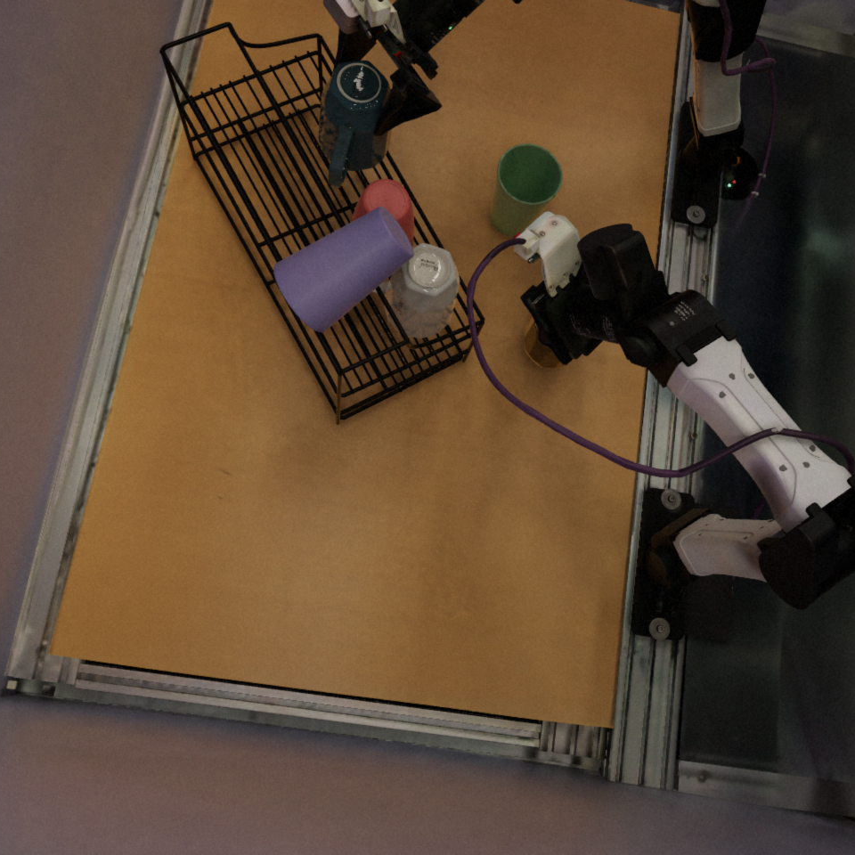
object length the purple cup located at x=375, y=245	14.3 cm.
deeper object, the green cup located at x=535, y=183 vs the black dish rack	The green cup.
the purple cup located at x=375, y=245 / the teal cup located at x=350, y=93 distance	17.7 cm.
